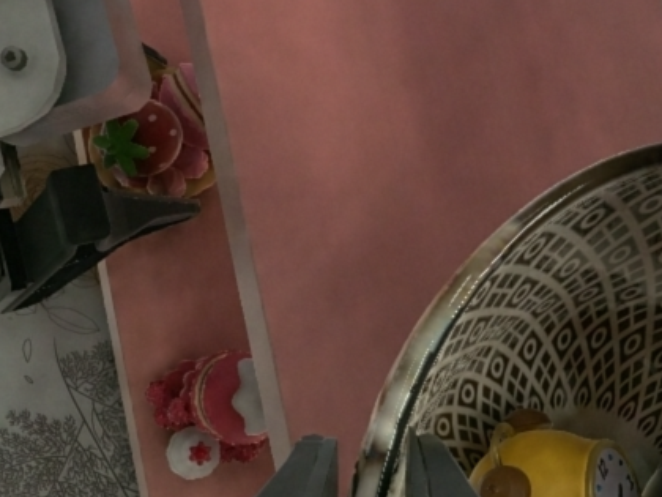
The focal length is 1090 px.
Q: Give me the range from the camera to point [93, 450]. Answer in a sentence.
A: Point [93, 450] lies at roughly 16.9 in from the camera.
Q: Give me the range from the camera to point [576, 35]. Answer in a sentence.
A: Point [576, 35] lies at roughly 12.2 in from the camera.
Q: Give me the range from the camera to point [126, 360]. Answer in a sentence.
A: Point [126, 360] lies at roughly 16.1 in from the camera.
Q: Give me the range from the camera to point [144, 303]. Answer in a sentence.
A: Point [144, 303] lies at roughly 16.4 in from the camera.
